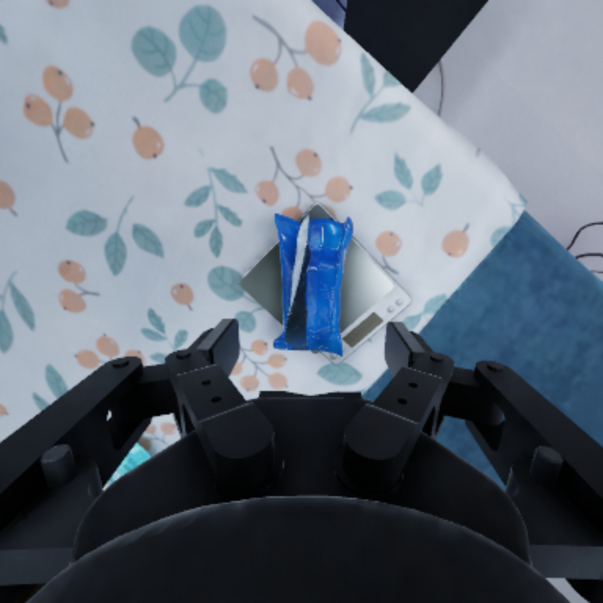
### Find the gripper displacement, left-right and up-down in the camera view, that aligns it with the spot at x=281, y=19.
a) left by 2 centimeters; down by 20 centimeters
b) left by 2 centimeters; up by 20 centimeters
c) right by 2 centimeters; down by 20 centimeters
d) right by 2 centimeters; up by 20 centimeters
b

### how far is the blue snack packet at x=313, y=285 in front of gripper along the direction its pointing
a) 16 centimeters
b) 29 centimeters
c) 55 centimeters
d) 8 centimeters
d

### Checking: how far is the spot at x=281, y=19 from my camera right now?
a) 21 centimeters
b) 11 centimeters
a

